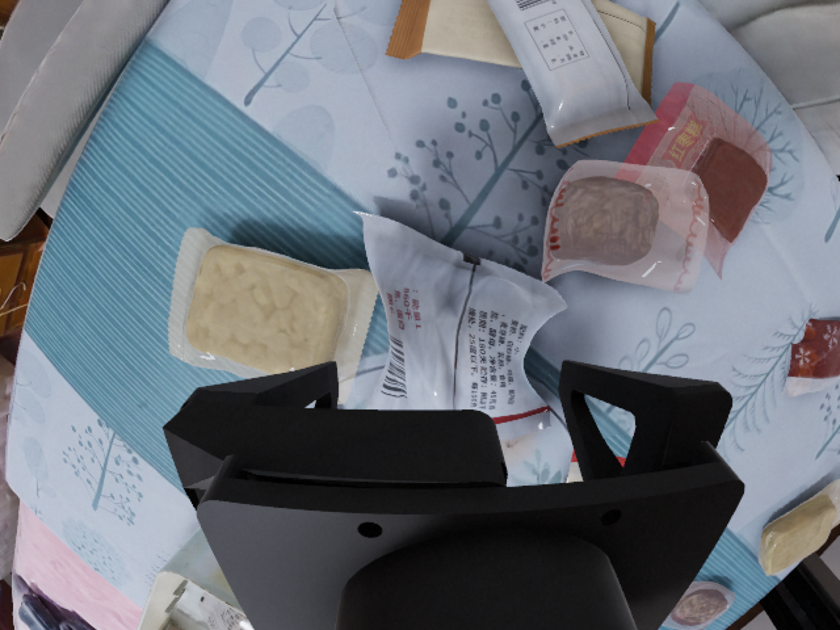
The clear snack packet @ (645,214) — left of the gripper or not? Yes or no?
Answer: no
on the wrist cam picture how far up or down is the white snack bag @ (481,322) from where the fingers aim
I need it in cm. Just the number. Count down as positive.
Answer: -2.0
In this image, is the reddish-brown snowflake packet @ (809,370) less than 20 centimetres from the tips of the fingers? Yes or no?
Answer: no
